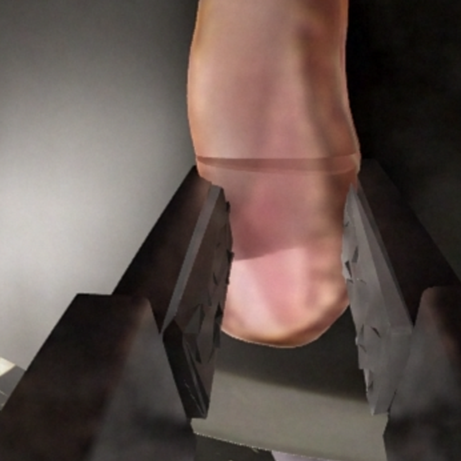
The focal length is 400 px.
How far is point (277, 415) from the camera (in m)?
0.12
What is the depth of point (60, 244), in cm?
9.9
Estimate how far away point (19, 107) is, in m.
0.09
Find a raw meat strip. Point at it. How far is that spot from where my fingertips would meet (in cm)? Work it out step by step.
Where the fingertips would meet: at (285, 204), depth ≈ 7.2 cm
Raw meat strip: at (275, 61), depth ≈ 5.4 cm
Ahead = object depth - fingertip depth = 5.4 - 7.2 = -1.8 cm
Right of the fingertips ≈ -0.2 cm
Down from the fingertips ≈ -2.0 cm
Straight-line distance = sqrt(ahead^2 + right^2 + down^2) = sqrt((-1.8)^2 + (-0.2)^2 + (-2.0)^2) = 2.7 cm
